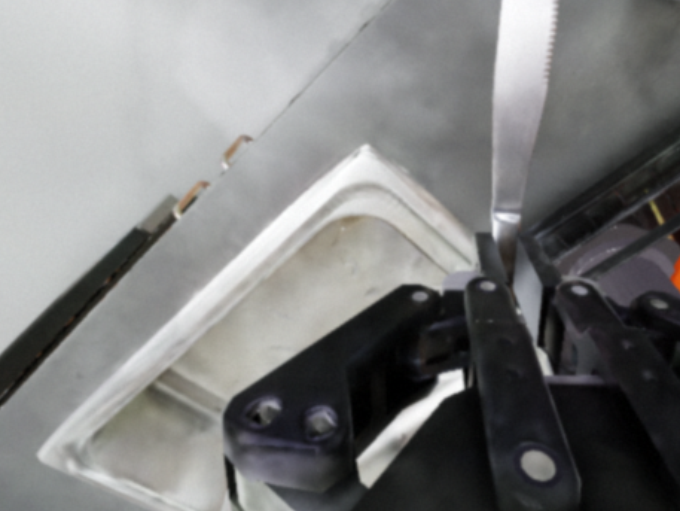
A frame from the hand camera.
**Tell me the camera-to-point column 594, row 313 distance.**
10.3 centimetres

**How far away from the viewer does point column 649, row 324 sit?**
10.2 centimetres

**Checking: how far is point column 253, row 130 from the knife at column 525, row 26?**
121.3 centimetres

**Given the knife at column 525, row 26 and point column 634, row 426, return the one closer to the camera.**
point column 634, row 426

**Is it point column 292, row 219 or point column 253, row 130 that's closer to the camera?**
point column 292, row 219

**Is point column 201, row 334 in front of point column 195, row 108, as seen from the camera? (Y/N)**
Y

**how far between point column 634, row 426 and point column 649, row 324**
4.1 centimetres

